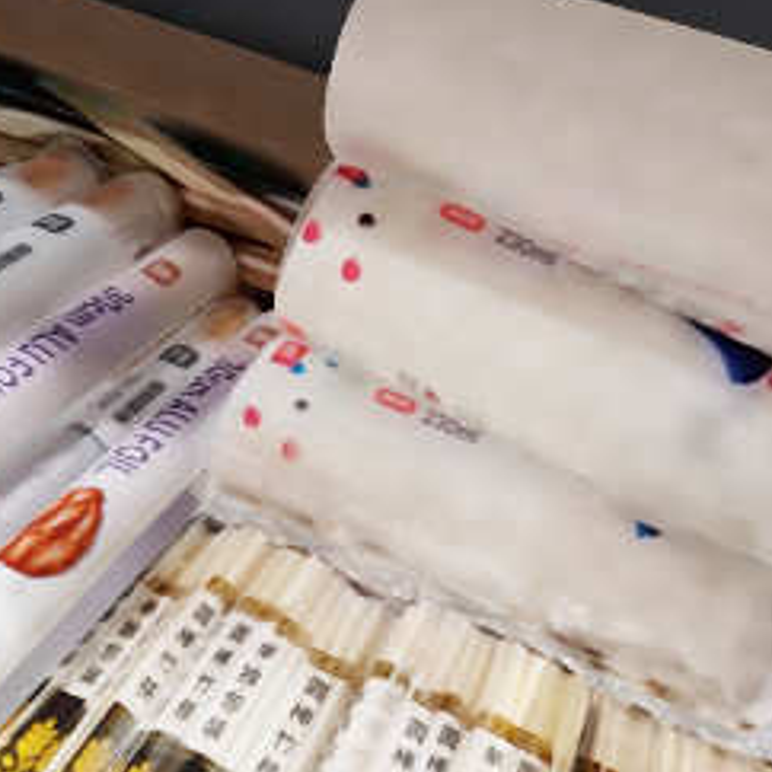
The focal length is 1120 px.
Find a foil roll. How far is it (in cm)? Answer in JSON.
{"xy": [17, 610], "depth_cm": 37.4}
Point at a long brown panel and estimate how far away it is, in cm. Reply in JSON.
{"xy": [135, 43], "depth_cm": 59.6}
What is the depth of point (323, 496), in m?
0.438
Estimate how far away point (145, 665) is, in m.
0.377
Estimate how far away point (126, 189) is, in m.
0.560
